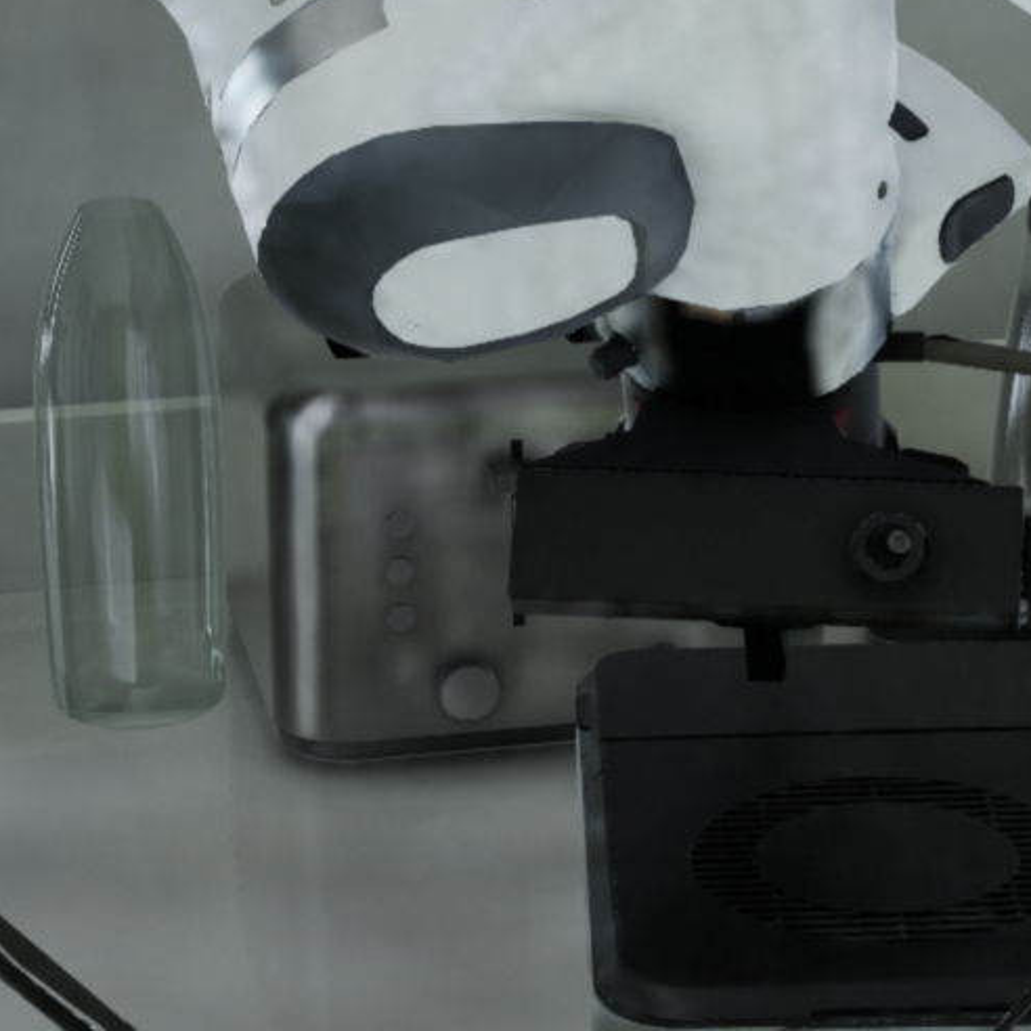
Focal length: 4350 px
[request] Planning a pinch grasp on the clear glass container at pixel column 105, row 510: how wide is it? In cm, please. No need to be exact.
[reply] 10 cm.
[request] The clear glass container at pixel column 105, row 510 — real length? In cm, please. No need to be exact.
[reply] 28 cm.
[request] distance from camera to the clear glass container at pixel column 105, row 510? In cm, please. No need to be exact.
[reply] 222 cm.
